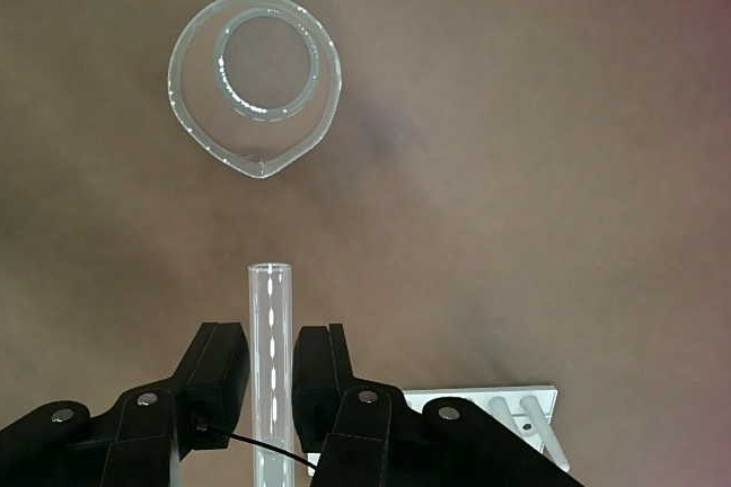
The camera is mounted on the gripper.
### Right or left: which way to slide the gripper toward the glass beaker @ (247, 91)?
left

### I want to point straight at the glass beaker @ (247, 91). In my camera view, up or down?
up

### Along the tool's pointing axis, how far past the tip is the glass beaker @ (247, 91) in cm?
15.8 cm

